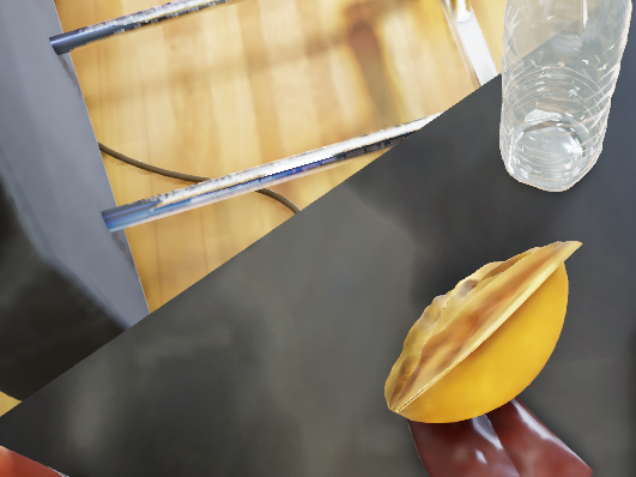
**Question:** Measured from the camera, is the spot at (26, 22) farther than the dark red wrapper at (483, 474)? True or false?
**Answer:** true

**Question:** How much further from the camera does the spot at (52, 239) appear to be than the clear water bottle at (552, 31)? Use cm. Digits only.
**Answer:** 35.0

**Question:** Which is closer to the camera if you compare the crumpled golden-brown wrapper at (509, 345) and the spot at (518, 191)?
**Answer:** crumpled golden-brown wrapper at (509, 345)

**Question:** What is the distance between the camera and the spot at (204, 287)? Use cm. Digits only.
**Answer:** 54.9

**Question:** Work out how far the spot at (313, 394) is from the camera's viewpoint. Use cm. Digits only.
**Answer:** 50.8

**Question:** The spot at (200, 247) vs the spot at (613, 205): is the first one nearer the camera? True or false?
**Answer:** false

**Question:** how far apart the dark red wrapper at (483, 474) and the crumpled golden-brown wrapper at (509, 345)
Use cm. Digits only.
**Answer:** 8.4

